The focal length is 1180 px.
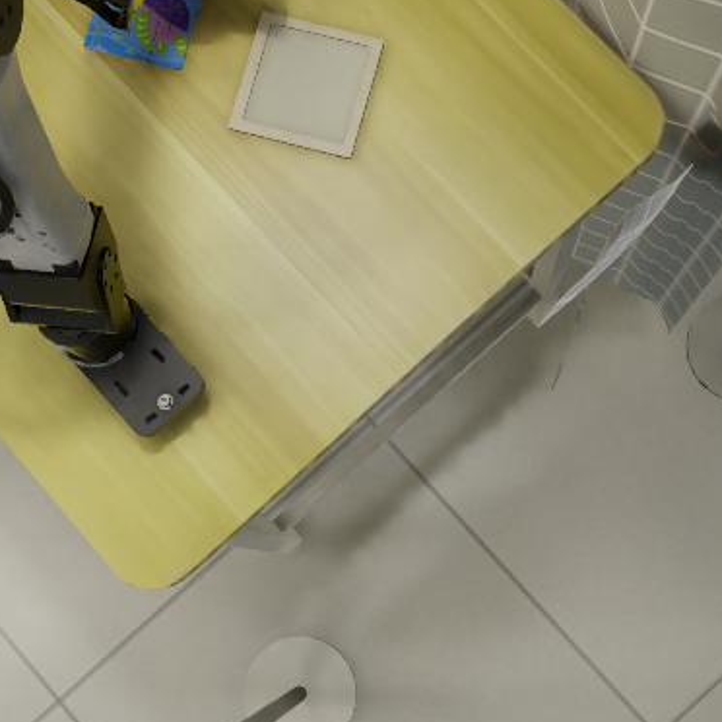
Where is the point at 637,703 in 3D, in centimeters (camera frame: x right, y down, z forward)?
(38.6, 47.7, 160.9)

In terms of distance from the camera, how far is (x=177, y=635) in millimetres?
1684

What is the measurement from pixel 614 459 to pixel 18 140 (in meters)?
1.14

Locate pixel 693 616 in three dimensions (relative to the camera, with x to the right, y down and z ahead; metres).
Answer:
(0.467, 0.358, 1.623)

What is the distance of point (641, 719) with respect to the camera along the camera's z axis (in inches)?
63.16

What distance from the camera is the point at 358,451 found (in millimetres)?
1532

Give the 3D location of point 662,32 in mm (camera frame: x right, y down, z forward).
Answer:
(234, -254, 920)

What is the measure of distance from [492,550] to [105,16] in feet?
3.14

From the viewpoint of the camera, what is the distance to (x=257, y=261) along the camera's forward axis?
3.281 ft

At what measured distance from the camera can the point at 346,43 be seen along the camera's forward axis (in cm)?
102.5

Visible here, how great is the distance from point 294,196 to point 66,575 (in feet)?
3.00

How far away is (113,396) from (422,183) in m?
0.31

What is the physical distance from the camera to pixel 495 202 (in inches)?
39.00

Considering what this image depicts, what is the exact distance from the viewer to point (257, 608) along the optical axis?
168.0 centimetres

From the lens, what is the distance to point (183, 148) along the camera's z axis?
1.02m

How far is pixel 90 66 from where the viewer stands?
3.428 ft

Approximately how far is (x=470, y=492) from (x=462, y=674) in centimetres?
25.8
